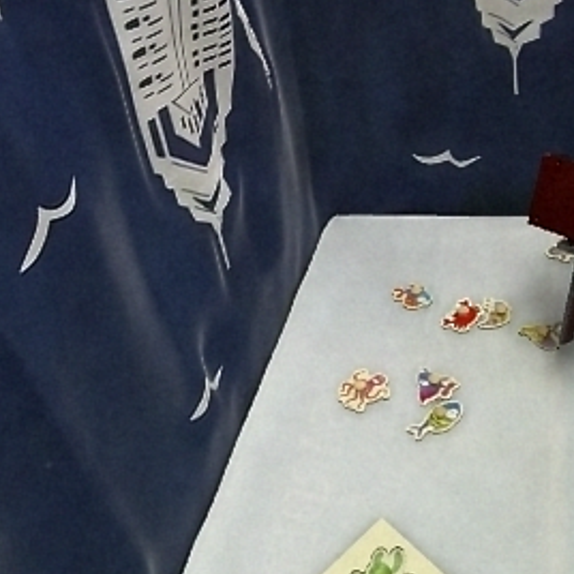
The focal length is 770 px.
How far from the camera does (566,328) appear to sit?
0.776 meters

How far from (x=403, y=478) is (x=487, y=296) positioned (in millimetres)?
270

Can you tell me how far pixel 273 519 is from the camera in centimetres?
77.8

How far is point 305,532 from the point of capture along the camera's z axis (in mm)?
761

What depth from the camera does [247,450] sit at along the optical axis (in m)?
0.845

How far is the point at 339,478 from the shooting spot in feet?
2.612

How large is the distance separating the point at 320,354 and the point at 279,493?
0.606 feet

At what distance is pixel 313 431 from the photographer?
0.846m

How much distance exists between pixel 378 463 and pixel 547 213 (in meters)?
0.300

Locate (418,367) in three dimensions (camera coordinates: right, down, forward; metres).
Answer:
(0.148, 0.086, 0.882)

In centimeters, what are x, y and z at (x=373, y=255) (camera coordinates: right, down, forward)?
(11.8, -4.5, 104.5)

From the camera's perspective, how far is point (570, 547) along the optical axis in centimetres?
69.7

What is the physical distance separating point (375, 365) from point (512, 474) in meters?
0.198

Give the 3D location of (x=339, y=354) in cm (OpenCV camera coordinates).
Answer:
(6.2, 7.5, 92.1)

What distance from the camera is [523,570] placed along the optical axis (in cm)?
69.1

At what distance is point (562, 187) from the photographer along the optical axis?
74.0cm
